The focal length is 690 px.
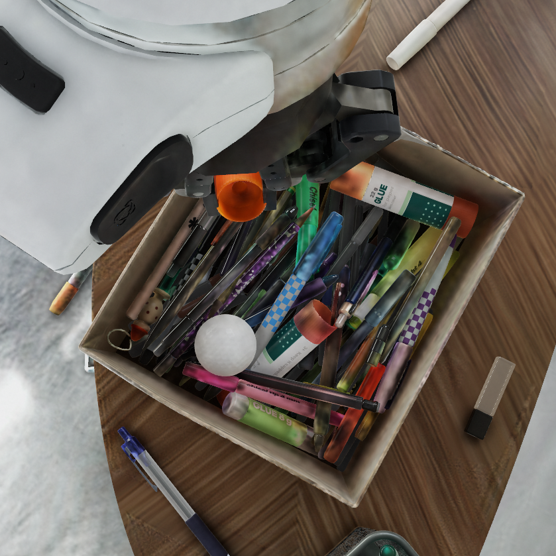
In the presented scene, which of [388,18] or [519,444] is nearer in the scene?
[519,444]

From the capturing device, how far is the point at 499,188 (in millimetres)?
461

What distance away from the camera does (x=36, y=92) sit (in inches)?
5.78

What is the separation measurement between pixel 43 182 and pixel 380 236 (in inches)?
15.67

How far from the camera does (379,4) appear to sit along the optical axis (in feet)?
1.921

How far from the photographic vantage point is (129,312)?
466 mm

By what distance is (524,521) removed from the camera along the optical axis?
84.3cm

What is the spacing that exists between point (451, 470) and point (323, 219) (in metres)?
0.219

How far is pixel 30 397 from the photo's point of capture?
1000mm

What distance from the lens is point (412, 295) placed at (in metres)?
0.482

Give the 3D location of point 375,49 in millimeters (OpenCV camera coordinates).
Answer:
(81, -190, 580)

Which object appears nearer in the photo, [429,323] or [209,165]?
[209,165]

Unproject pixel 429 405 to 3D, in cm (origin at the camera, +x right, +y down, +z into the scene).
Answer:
(11.9, 10.0, 53.9)

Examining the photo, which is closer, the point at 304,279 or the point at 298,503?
the point at 304,279

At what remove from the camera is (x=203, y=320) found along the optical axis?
0.494 meters

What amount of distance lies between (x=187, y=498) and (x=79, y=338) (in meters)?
0.553

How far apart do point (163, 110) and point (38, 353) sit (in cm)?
93.9
